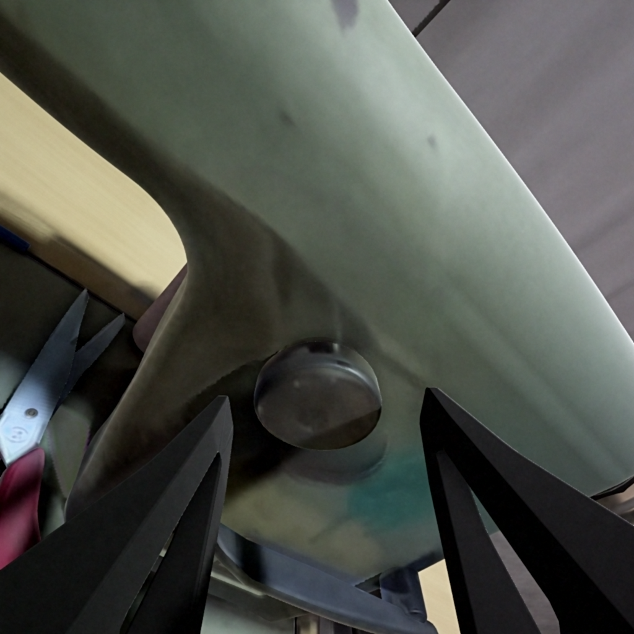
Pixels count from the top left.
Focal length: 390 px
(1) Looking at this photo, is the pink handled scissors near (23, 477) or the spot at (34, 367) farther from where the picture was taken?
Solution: The spot at (34, 367)
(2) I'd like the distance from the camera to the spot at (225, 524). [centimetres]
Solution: Approx. 16.8cm
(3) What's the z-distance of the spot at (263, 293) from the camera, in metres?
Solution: Approx. 0.104m
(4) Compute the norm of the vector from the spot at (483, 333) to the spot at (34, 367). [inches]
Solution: Approx. 8.2in
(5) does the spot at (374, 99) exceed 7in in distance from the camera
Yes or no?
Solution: No
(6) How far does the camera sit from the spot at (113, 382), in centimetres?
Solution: Approx. 23.5cm
